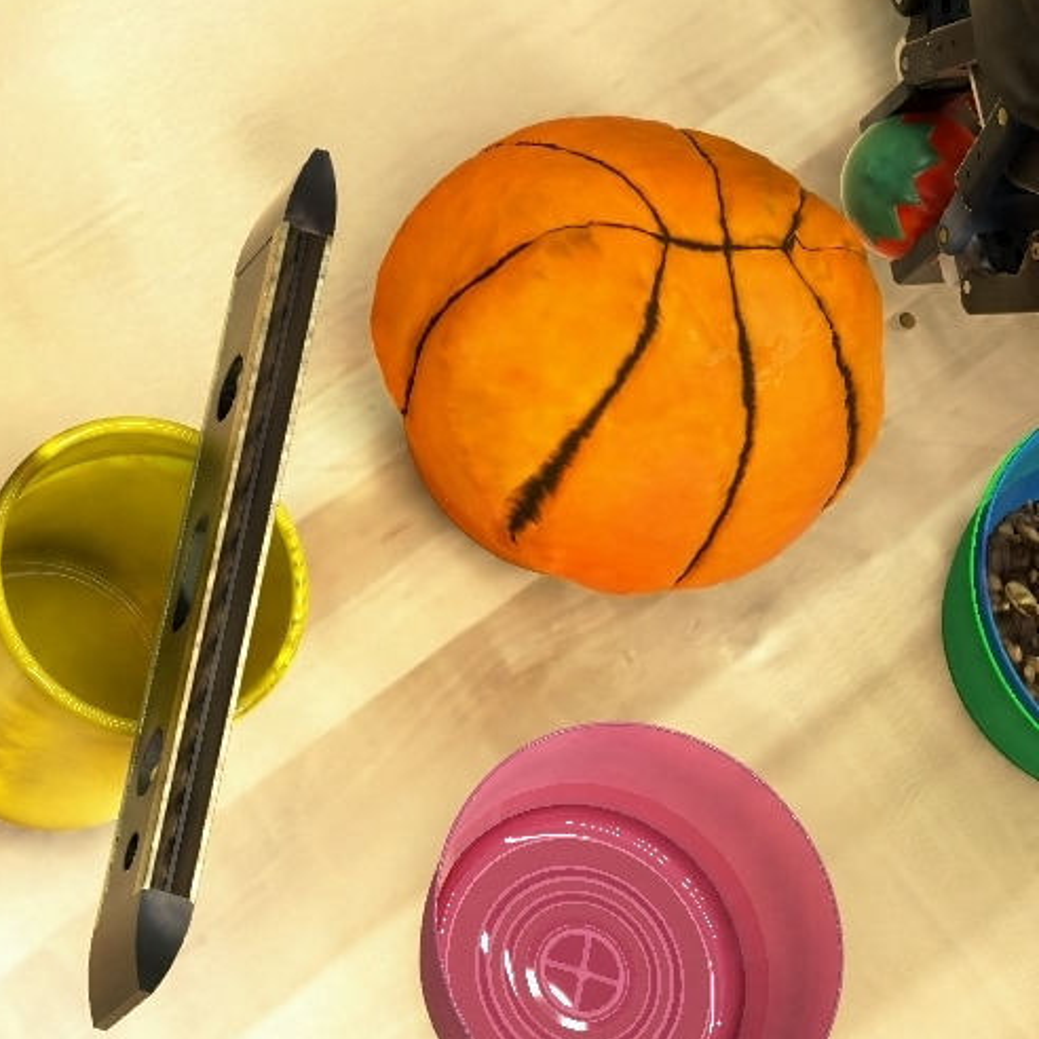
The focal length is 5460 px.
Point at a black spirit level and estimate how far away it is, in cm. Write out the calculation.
Location: (273, 387)
Edges: (122, 1019), (306, 158)
Size in pixels = √((306 − 122)² + (1019 − 158)²) = 880 px
Physical size ≈ 23.1 cm
Distance = focal length × physical size ÷ size in pixels = 5460 × 23.1 ÷ 880 = 143.3 cm
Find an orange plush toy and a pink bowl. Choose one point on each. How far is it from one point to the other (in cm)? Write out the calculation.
Orange plush toy: pixel (706, 429), depth ≈ 144.2 cm
Pink bowl: pixel (556, 974), depth ≈ 151.0 cm
Gap in the image plane ≈ 15.4 cm
Depth gap = 151.0 − 144.2 = 6.8 cm
Straight-line distance = √(gap in the image plane² + depth gap²) = √(15.4² + 6.8²) = 16.8 cm
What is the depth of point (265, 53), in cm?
157.6
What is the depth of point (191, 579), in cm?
138.8
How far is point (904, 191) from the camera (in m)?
1.56
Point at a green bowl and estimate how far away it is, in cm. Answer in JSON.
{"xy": [1016, 746], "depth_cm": 155.9}
